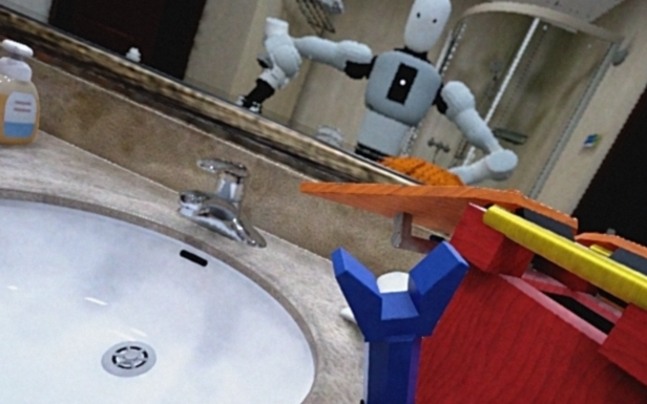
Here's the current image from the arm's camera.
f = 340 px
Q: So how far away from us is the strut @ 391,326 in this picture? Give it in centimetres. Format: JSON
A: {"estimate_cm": 9.2}
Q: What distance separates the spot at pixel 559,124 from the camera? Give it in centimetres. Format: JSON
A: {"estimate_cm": 48.9}
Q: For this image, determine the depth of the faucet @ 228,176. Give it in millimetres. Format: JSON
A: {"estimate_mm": 513}
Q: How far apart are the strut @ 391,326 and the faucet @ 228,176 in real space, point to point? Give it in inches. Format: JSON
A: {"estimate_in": 17.9}
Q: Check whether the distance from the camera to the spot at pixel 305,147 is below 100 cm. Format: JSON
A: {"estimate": true}
